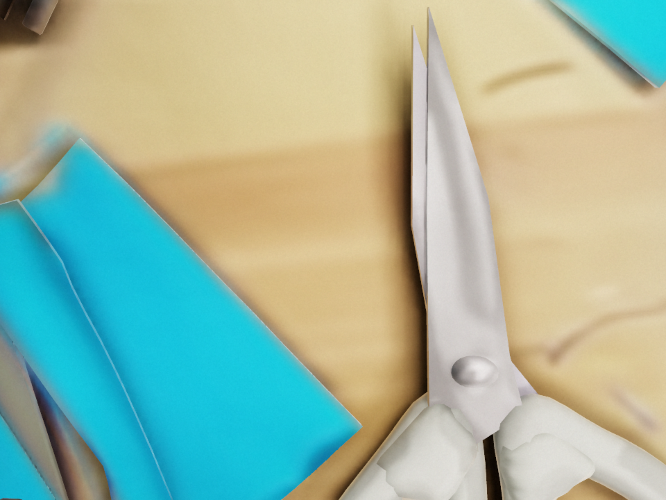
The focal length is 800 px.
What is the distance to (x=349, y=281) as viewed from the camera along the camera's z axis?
0.18 m

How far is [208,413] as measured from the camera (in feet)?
0.57

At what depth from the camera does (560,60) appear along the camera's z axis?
0.17 m

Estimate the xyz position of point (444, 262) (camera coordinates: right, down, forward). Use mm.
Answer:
(23, 3, 166)

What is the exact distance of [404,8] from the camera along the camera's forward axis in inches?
6.70

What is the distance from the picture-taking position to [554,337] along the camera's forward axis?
0.600ft

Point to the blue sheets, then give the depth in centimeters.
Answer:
[49,319], 15.9 centimeters

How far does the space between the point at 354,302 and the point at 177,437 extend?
0.162 feet

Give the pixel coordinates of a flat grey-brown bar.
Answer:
(46, 9)

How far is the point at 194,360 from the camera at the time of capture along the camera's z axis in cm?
17.3

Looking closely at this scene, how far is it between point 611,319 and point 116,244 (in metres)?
0.11

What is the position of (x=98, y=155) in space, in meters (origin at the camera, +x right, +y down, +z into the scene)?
(-0.050, -0.020, 0.169)

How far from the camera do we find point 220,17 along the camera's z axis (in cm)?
16.9

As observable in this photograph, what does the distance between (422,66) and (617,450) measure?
9.2cm

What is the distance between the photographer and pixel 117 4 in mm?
168

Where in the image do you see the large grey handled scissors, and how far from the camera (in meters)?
[474,372], 0.169 meters

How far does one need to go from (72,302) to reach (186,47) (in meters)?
0.06
